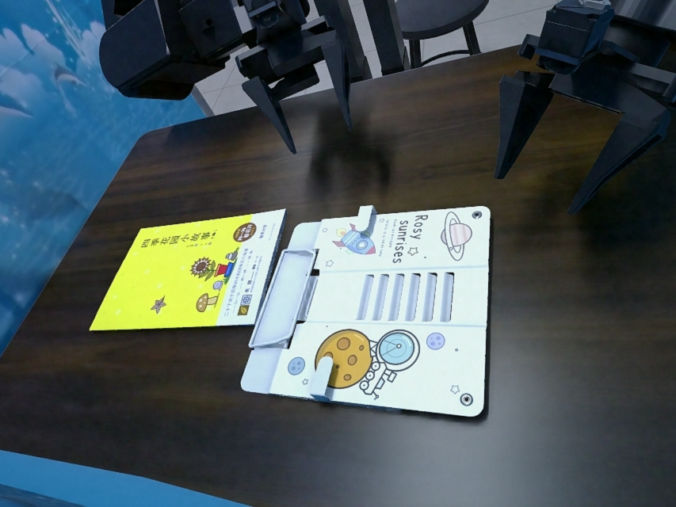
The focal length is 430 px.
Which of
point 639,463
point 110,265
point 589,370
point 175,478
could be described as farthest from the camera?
point 110,265

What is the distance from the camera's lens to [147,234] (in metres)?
0.61

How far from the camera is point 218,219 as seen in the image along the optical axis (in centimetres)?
57.6

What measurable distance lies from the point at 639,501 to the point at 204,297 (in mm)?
425

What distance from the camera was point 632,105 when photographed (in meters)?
0.26

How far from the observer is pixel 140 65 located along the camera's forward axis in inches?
22.74

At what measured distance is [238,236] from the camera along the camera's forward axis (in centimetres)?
53.9

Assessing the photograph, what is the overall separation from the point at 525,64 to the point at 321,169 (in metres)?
0.30

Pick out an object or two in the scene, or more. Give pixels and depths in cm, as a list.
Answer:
- yellow book (197, 291): 50.2 cm
- book stand (356, 283): 43.3 cm

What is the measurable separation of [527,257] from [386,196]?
0.575 feet

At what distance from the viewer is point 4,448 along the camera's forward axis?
18.45 inches

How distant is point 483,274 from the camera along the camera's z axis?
1.258 feet

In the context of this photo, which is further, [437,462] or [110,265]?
[110,265]

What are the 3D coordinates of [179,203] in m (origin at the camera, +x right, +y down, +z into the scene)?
(-0.238, -0.076, 0.640)

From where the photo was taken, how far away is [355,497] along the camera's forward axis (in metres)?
0.32

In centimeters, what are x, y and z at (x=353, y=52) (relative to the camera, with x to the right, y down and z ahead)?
(3.4, -43.0, 91.3)

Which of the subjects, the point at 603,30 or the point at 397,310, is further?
the point at 397,310

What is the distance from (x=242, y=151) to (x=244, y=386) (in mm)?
388
